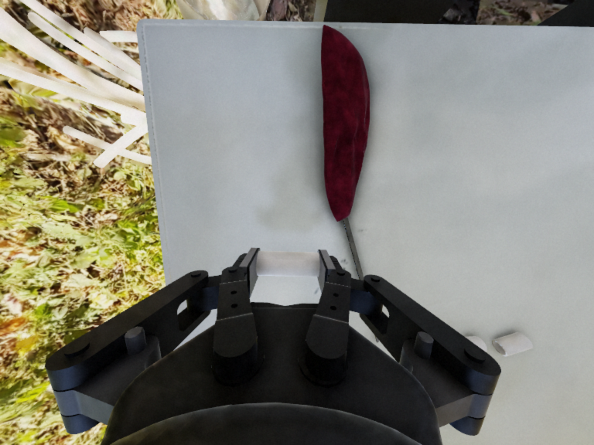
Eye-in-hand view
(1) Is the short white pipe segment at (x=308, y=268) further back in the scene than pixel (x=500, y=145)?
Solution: No.
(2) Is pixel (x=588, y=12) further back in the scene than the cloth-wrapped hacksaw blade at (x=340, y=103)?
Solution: Yes.
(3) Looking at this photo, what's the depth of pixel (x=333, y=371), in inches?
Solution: 1.9 in.
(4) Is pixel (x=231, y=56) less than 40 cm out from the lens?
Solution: Yes.
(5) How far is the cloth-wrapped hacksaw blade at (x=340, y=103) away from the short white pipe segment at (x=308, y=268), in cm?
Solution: 13.9 cm.
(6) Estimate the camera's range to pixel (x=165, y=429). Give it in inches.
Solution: 0.9 in.
